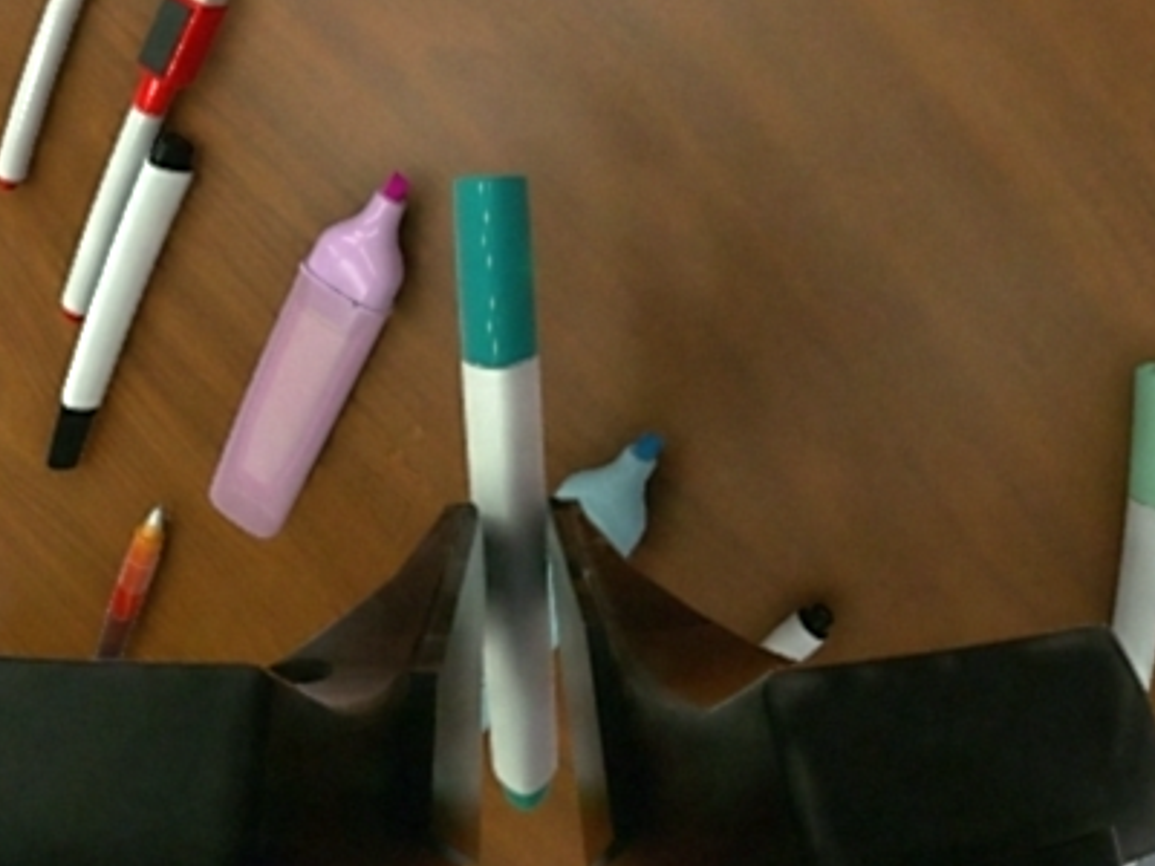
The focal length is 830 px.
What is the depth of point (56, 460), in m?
0.24
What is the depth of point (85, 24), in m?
0.19
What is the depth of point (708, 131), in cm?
16.0
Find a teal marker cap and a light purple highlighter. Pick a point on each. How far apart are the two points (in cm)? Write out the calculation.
Teal marker cap: at (480, 209), depth ≈ 12.3 cm
Light purple highlighter: at (350, 295), depth ≈ 18.4 cm
Offset across the image ≈ 3.3 cm
Depth offset = 18.4 - 12.3 = 6.1 cm
Total distance = √(offset across the image² + depth offset²) = √(3.3² + 6.1²) = 6.9 cm
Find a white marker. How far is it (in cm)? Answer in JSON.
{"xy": [503, 431], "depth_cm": 13.3}
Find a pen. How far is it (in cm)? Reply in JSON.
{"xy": [134, 575], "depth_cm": 25.0}
